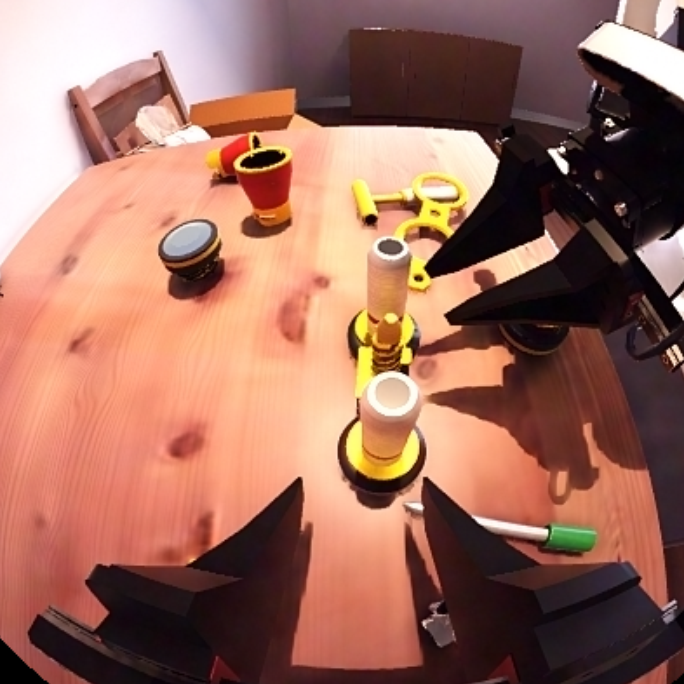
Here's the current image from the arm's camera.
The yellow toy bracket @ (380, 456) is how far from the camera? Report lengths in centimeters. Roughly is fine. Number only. 14
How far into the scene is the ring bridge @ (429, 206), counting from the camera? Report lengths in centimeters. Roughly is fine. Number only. 27
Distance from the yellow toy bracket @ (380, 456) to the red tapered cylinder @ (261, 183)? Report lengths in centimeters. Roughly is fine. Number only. 22
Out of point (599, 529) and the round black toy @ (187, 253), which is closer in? point (599, 529)
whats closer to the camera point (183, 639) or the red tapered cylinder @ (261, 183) point (183, 639)
